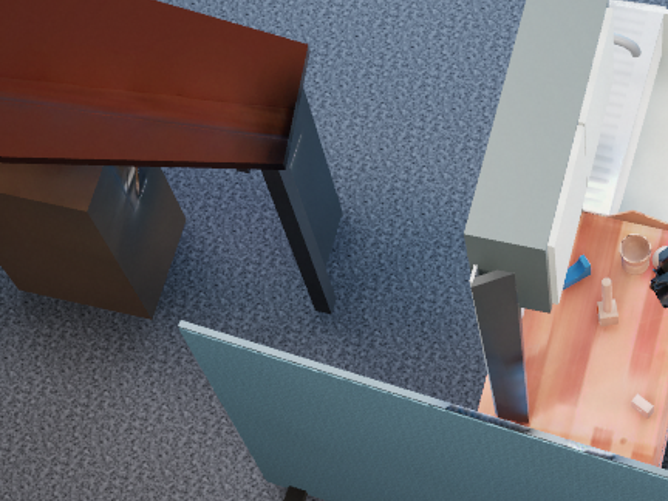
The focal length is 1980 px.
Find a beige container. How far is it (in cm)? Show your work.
Location: (640, 252)
Endpoints: (635, 233), (635, 275)
Apparent span = 275 - 233 = 42 px
Actual span: about 6.3 cm
Distance from the camera = focal length * actual span / apparent span = 1980 * 6.3 / 42 = 297.0 cm
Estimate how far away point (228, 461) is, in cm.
335.5
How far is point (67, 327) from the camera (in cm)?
346.8
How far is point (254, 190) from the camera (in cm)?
355.1
